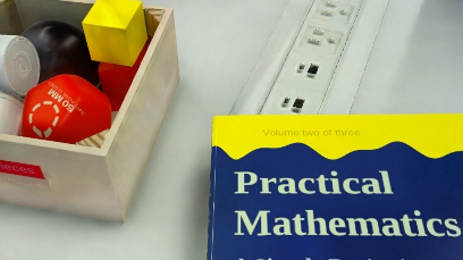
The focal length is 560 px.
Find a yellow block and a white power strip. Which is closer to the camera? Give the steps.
Yellow block: pixel (116, 33), depth ≈ 34.6 cm
White power strip: pixel (295, 68), depth ≈ 41.9 cm
Comparison: 34.6 < 41.9
Closer: yellow block
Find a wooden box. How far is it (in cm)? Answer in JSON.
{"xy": [26, 177], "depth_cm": 32.4}
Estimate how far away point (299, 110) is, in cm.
39.2
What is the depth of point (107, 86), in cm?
37.5
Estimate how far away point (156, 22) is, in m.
0.36
